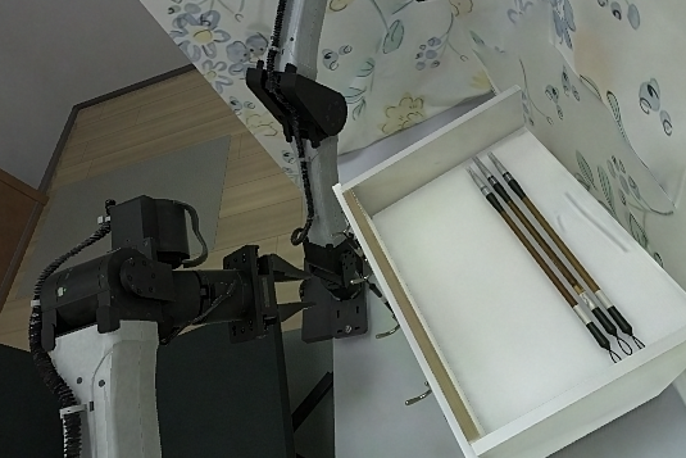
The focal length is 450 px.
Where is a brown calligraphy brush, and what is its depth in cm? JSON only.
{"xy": [548, 271], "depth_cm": 47.5}
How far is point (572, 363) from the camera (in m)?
0.432
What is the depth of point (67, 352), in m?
0.347
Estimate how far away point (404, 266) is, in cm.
53.9
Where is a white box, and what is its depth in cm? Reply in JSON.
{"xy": [444, 275], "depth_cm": 51.8}
